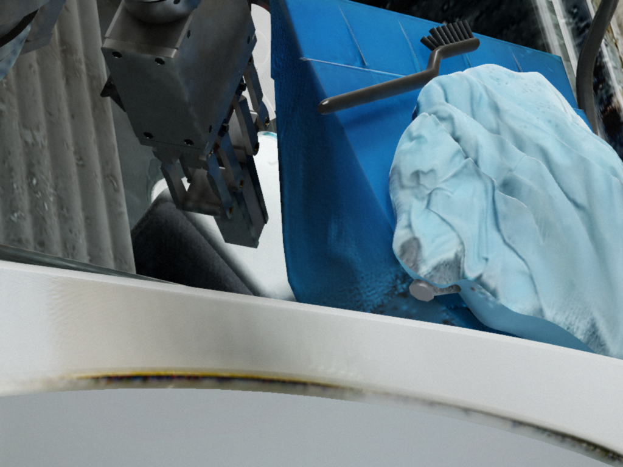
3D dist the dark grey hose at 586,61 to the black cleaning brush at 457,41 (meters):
0.153
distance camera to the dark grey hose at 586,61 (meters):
1.192
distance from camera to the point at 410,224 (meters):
0.935
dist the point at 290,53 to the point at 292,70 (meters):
0.010
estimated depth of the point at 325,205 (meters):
0.970
